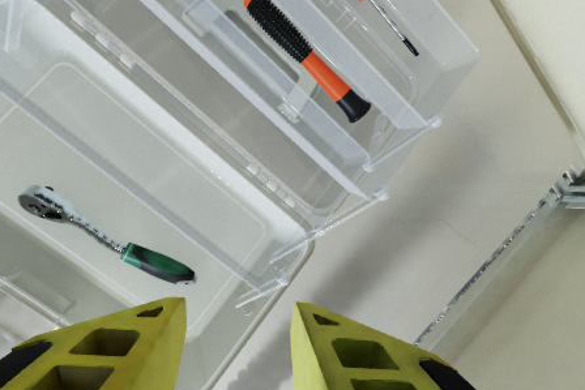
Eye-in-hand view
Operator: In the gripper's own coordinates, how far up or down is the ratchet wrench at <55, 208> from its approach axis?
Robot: Down by 3.8 cm
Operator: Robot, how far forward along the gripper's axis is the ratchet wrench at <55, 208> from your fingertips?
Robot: Approximately 13.9 cm
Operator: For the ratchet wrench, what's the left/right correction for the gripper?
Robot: Left by 14.9 cm
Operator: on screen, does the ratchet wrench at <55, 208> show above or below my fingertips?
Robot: Above
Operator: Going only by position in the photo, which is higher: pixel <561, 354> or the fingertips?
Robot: The fingertips
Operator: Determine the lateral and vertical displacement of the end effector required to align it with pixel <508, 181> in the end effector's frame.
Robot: Right by 30.9 cm, then down by 7.2 cm
